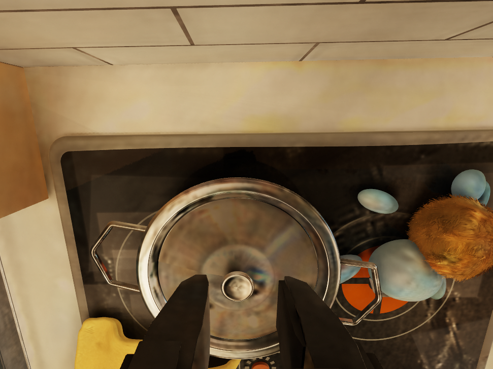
In order to align with the plush toy @ (438, 251), should the arm translate left or right?
A: left
B: right
B
you're the gripper. is the steel pot @ (326, 279) less than 7 centimetres from your fingertips?
A: Yes
B: No
A
Range to the plush toy @ (438, 251)?
A: 13.1 centimetres
B: 5.0 centimetres
C: 21.1 centimetres
D: 8.1 centimetres
A
Where is the spot at (391, 281) left-right relative to the gripper fingers, and how far?
A: 7.8 centimetres to the right
B: 7.8 centimetres to the left
A
Tell me how much farther the gripper must advance to line up with the spot at (89, 279).
A: 10.3 centimetres
B: 5.5 centimetres
B
How far does the TCP still need to travel forward to reach the level of the spot at (391, 281)?
A: 2.7 centimetres
B: 0.8 centimetres
C: 1.5 centimetres
A
